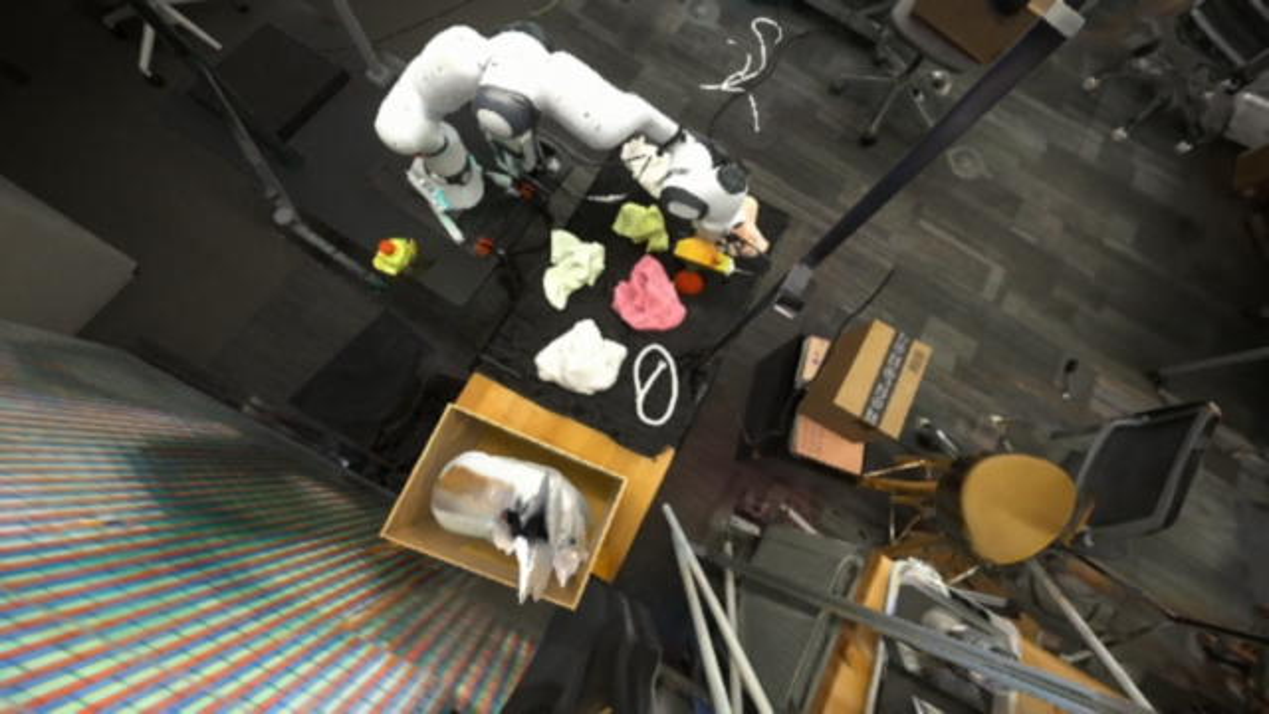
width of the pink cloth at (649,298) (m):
0.2
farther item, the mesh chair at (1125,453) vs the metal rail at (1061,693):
mesh chair
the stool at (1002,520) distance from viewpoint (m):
1.4
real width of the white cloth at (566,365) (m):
0.2
